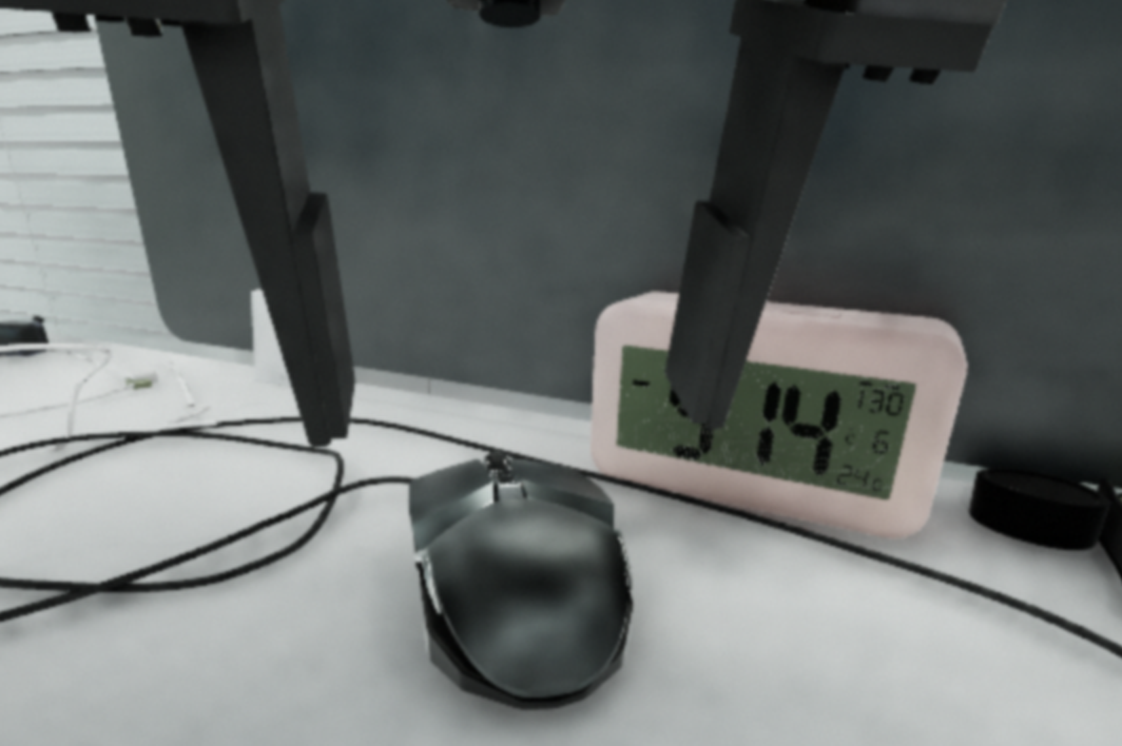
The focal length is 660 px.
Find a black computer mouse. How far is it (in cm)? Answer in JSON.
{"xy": [505, 631], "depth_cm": 16.2}
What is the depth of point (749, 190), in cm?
11.8
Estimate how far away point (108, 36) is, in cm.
37.3
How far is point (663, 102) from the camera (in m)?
0.276
